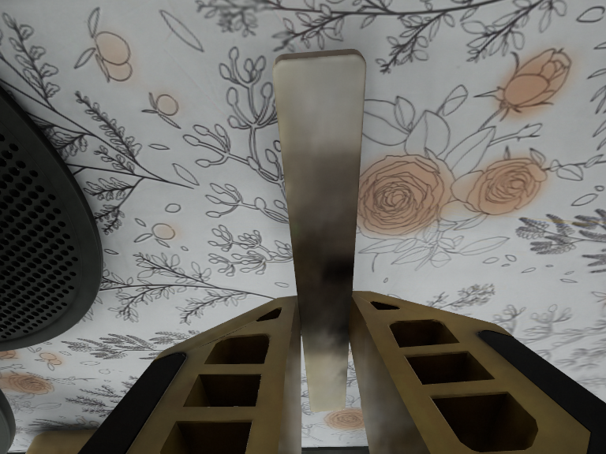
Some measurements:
[INFO] the spot at (42, 28) range from camera (m): 0.10
[INFO] deeper of the beige wooden stick at (324, 288) and the spot at (409, 76): spot at (409, 76)
[INFO] nearer the camera, the spot at (181, 62) or the spot at (136, 183): spot at (181, 62)
[INFO] the spot at (317, 123) distance from the spot at (181, 62) (m): 0.07
[INFO] depth of the spot at (444, 48) (m): 0.10
[INFO] nearer item, the spot at (317, 123) vs the spot at (582, 170): spot at (317, 123)
